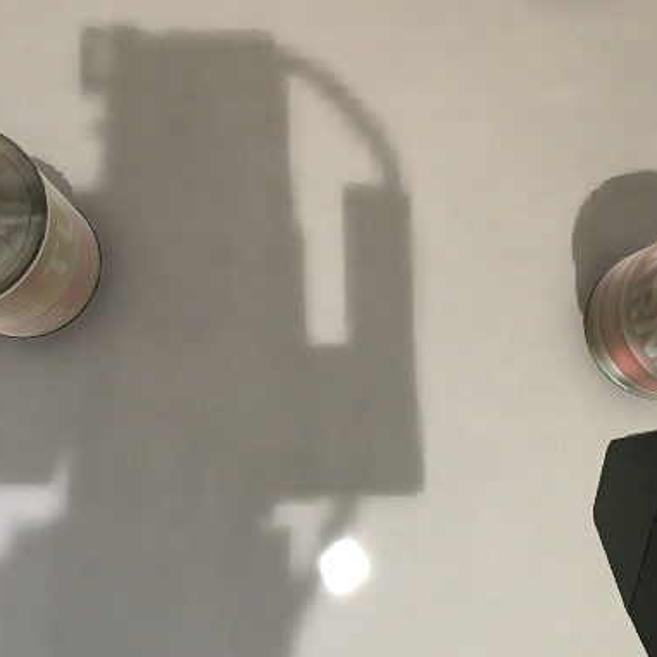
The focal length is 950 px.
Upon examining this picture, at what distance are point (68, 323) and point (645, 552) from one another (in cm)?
26.6

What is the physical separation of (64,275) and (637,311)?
0.176 meters

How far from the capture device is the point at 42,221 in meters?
0.262

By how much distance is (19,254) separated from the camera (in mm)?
260

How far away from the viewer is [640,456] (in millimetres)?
98

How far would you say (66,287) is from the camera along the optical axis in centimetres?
29.9

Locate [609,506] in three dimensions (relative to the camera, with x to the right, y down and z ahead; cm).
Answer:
(3.1, 2.0, 10.7)

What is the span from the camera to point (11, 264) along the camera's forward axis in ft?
0.852

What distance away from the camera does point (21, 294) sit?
0.883 feet

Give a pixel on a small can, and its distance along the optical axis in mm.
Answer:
(6, 269), 260 mm

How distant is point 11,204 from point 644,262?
7.47 inches

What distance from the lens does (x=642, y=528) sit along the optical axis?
97 millimetres

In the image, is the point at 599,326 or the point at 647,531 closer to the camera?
the point at 647,531

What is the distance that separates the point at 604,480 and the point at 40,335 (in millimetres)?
258

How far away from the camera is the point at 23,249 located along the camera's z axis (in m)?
0.260

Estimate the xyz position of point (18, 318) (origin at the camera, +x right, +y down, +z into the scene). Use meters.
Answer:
(-0.096, -0.003, 0.290)

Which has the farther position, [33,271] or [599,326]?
[599,326]

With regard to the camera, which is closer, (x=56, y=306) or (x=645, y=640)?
(x=645, y=640)
